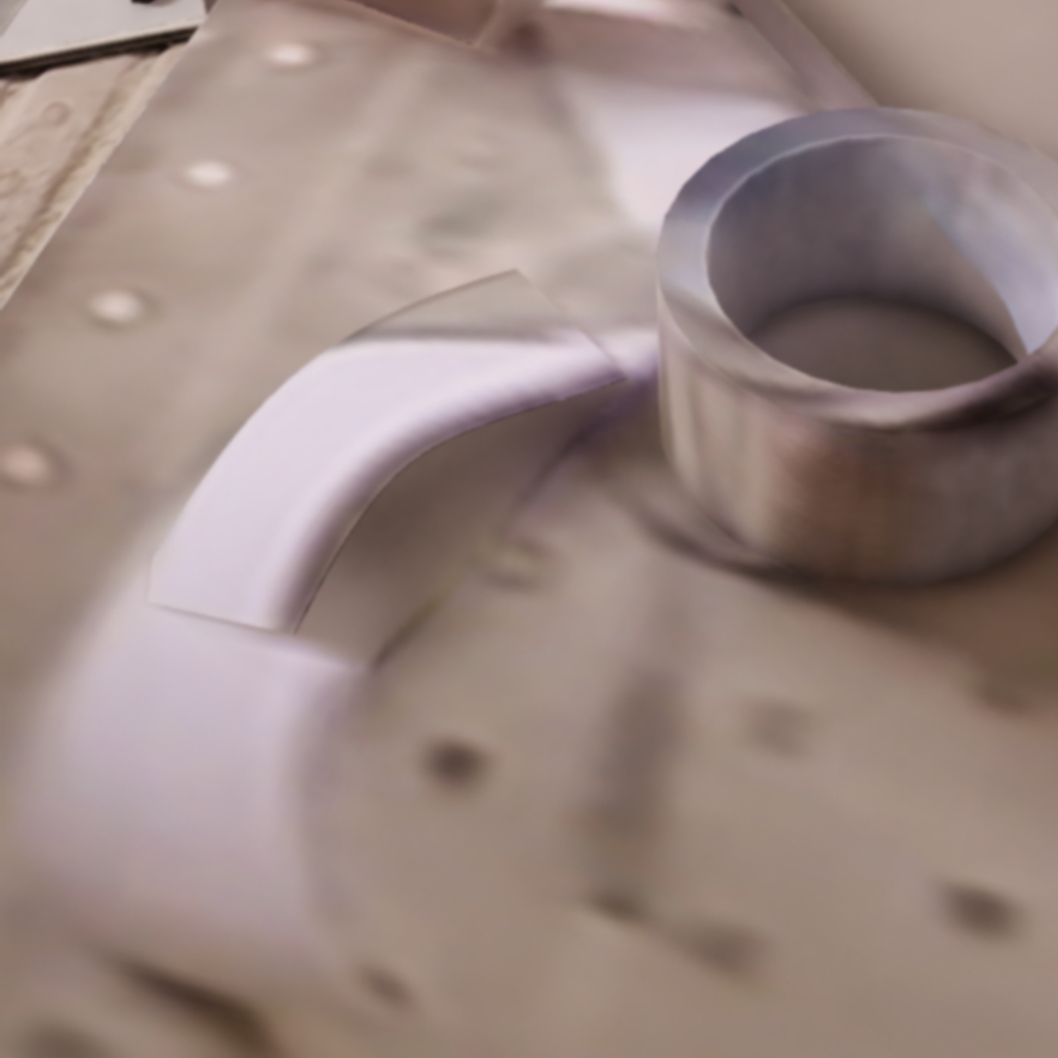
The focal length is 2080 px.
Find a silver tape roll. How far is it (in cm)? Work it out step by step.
Pixel: (866, 235)
Opposite edges: (889, 107), (889, 585)
Size in the image = 585 - 107 = 478 px
Actual size ≈ 10.7 cm
Distance = focal length * actual size / size in the image = 2080 * 10.7 / 478 = 46.6 cm
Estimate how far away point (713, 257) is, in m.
0.44
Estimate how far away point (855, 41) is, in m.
0.52
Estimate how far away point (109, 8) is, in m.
1.19
